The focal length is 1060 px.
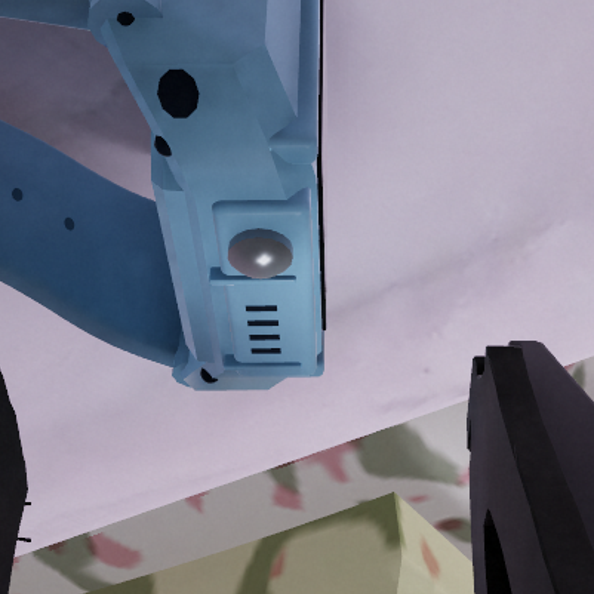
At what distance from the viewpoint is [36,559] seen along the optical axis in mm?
577

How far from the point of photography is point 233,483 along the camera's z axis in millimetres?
505

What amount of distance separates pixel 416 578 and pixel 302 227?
0.346 metres

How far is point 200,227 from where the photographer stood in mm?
94

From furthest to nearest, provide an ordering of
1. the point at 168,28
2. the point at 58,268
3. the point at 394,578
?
the point at 394,578 > the point at 58,268 > the point at 168,28

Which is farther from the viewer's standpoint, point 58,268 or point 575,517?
point 58,268

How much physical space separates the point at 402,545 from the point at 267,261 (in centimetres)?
33.7

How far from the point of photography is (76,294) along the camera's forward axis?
12.7 cm

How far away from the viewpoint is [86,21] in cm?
8.7

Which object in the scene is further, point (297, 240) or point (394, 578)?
point (394, 578)

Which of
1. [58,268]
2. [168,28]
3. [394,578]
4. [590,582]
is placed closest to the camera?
[590,582]

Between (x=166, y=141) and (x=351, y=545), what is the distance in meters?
0.359

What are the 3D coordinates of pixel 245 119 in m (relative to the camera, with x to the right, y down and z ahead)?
(-0.004, -0.015, 0.087)

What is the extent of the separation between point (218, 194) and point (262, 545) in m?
0.388

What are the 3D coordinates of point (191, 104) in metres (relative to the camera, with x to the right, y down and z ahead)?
(-0.009, -0.016, 0.086)

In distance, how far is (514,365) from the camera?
0.073m

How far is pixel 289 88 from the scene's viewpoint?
8.9cm

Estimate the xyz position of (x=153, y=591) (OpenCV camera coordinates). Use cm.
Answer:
(-6.3, 13.0, 48.8)

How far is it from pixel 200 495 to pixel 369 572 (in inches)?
4.94

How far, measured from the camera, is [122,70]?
85mm

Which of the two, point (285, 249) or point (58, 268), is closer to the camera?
point (285, 249)

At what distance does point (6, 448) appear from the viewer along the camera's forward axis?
87mm
